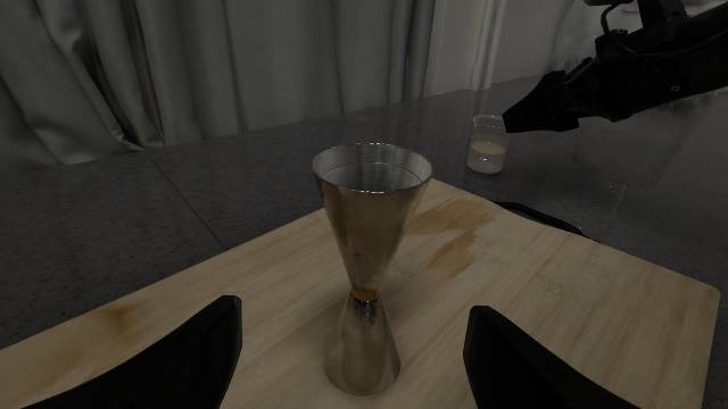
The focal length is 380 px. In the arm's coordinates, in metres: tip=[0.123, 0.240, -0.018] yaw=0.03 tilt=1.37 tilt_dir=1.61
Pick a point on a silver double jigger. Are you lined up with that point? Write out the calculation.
Silver double jigger: pixel (362, 205)
Spot straight below the gripper: below the image
Offset right in the image: about 0.002 m
Offset up in the image: about 0.026 m
Image right, in the arm's axes = (cos(yaw), sin(yaw)) = (cos(0.03), sin(0.03)) = (1.000, 0.030)
Image up, in the arm's axes = (-sin(yaw), cos(yaw)) = (-0.030, 1.000)
Move = offset right * image right + offset up * image up = 0.002 * (1.000, 0.030) + 0.026 * (-0.030, 1.000) = (0.001, 0.026) m
New position = tip + move = (0.123, 0.240) + (0.001, 0.026) = (0.124, 0.266) m
Length of the move = sqrt(0.001^2 + 0.026^2) = 0.026 m
Lined up (within 0.02 m)? 0.026 >= 0.02, so no
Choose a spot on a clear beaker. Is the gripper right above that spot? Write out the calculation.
Clear beaker: pixel (484, 148)
Spot straight below the gripper: below the image
Offset right in the image: about 0.145 m
Offset up in the image: about 0.334 m
Image right, in the arm's axes = (cos(yaw), sin(yaw)) = (cos(0.03), sin(0.03)) = (1.000, 0.030)
Image up, in the arm's axes = (-sin(yaw), cos(yaw)) = (-0.030, 1.000)
Move = offset right * image right + offset up * image up = 0.145 * (1.000, 0.030) + 0.334 * (-0.030, 1.000) = (0.135, 0.338) m
New position = tip + move = (0.123, 0.240) + (0.135, 0.338) = (0.258, 0.578) m
Length of the move = sqrt(0.135^2 + 0.338^2) = 0.364 m
Lined up (within 0.02 m)? 0.364 >= 0.02, so no
